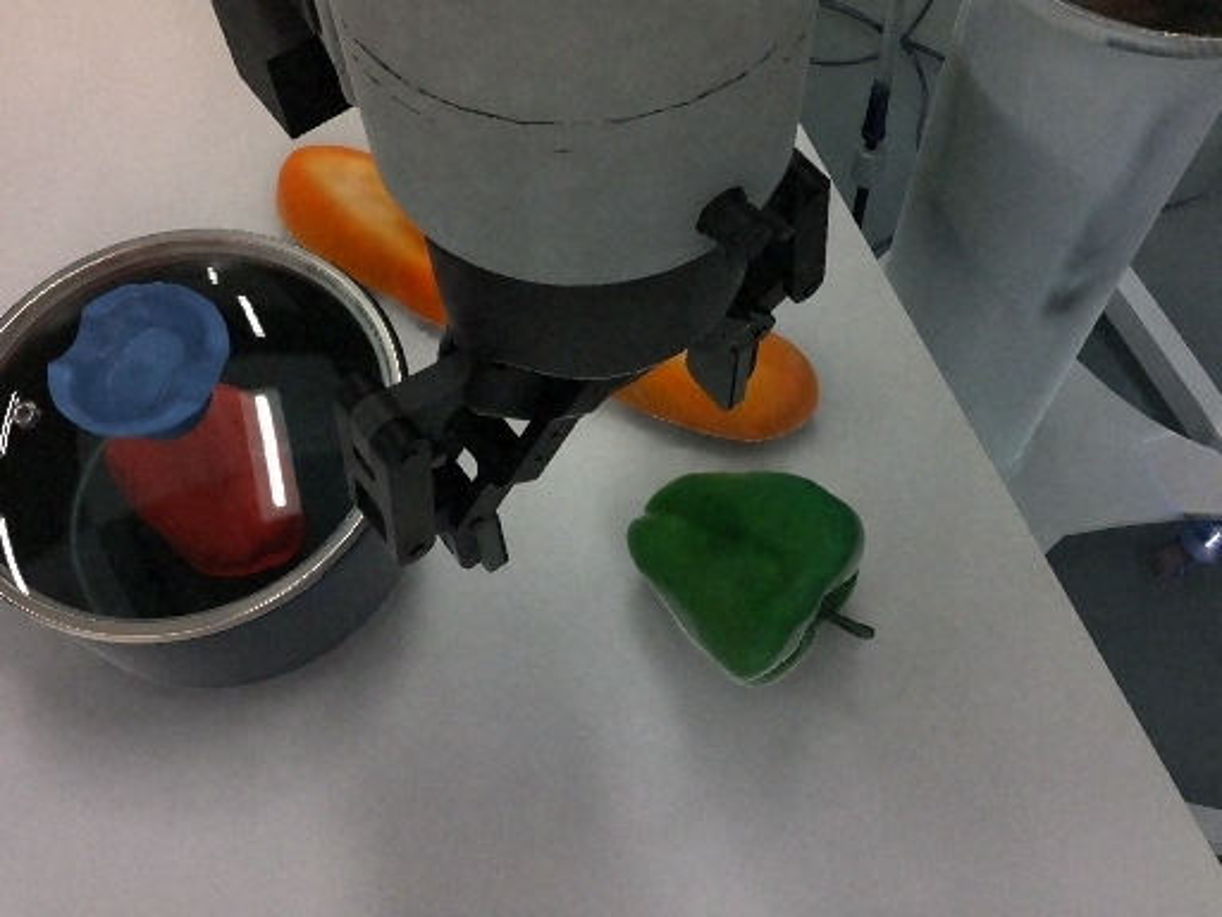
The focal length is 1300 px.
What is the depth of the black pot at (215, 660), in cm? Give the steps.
Actual span ≈ 11.1 cm
Edge pixels: (129, 671), (402, 571)
Span in the image = √((402 − 129)² + (671 − 571)²) = 291 px
Depth = focal length × actual span / span in the image = 1300 × 11.1 / 291 = 49.6 cm
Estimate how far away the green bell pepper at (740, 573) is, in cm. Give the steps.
Actual span ≈ 8.1 cm
Edge pixels: (666, 607), (861, 518)
Span in the image = √((861 − 666)² + (607 − 518)²) = 214 px
Depth = focal length × actual span / span in the image = 1300 × 8.1 / 214 = 49.2 cm
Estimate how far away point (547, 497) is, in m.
0.56
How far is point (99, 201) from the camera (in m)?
0.64
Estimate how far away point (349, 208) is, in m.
0.60
